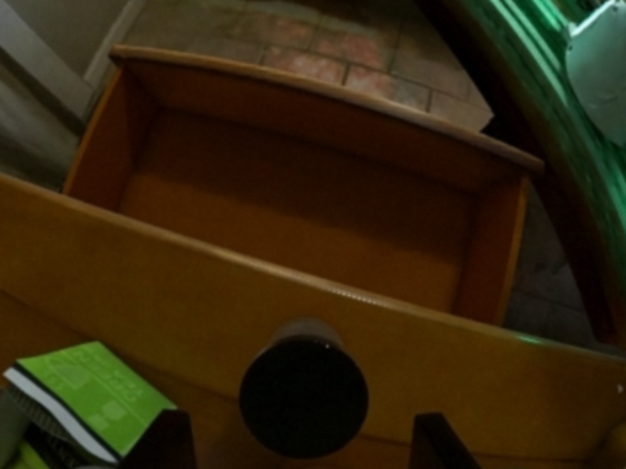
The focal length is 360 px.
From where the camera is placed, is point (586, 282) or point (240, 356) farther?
point (586, 282)

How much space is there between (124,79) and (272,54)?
951 millimetres

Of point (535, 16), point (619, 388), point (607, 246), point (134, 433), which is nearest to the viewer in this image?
point (134, 433)

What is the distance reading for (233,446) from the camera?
0.192m

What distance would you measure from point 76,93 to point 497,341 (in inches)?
57.53

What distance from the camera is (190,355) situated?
200 millimetres

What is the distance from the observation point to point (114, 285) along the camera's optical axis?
20.5cm

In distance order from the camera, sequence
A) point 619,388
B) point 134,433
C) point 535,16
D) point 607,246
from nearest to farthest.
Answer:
1. point 134,433
2. point 619,388
3. point 607,246
4. point 535,16

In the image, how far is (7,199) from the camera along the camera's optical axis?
8.38 inches

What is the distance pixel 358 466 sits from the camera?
0.191 metres

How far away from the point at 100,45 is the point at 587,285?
1.625 meters

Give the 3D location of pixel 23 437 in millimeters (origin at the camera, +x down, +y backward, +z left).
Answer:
(126, -149, 181)

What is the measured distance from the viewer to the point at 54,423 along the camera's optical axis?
11.3cm

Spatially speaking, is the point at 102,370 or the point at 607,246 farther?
the point at 607,246

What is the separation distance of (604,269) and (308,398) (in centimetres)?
41.2

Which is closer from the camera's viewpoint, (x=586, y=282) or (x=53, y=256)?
(x=53, y=256)

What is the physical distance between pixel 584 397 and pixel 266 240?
389mm

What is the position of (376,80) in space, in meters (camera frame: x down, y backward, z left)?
(-0.547, -1.192, -0.227)

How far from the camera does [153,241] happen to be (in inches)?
8.26

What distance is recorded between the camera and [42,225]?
0.690ft

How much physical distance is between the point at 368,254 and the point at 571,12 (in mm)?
488

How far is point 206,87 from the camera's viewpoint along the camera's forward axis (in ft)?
1.305

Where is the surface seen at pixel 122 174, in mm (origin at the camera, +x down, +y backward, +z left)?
(-84, -450, 264)
